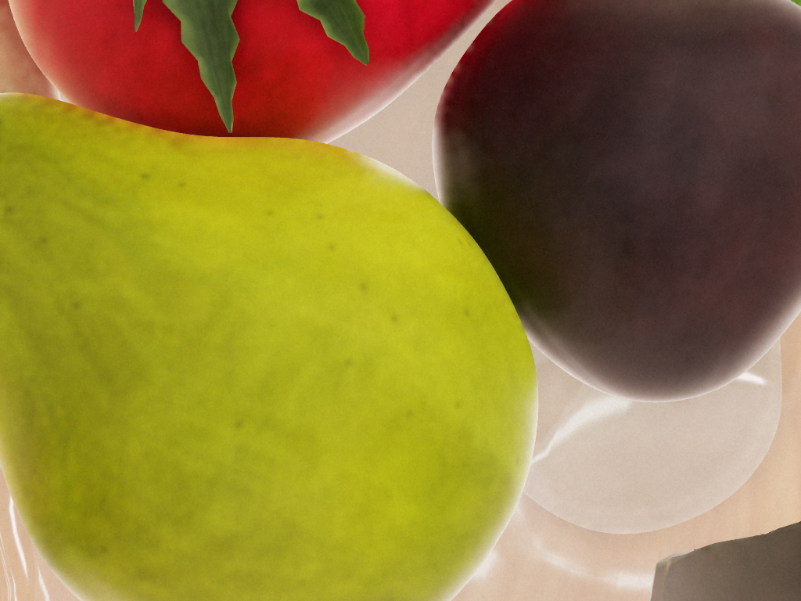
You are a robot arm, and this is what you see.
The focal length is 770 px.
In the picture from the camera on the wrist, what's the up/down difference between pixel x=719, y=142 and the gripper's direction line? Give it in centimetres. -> up 4.6
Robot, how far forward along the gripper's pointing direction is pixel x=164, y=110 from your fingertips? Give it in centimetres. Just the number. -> 2.6
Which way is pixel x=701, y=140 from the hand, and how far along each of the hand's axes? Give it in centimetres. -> right 4.4; up 4.6; forward 0.7
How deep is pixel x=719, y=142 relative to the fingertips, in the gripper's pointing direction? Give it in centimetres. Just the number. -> 0.7
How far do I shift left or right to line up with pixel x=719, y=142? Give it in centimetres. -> right 4.6
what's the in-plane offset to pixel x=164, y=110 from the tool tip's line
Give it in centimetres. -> left 2.1; up 4.8
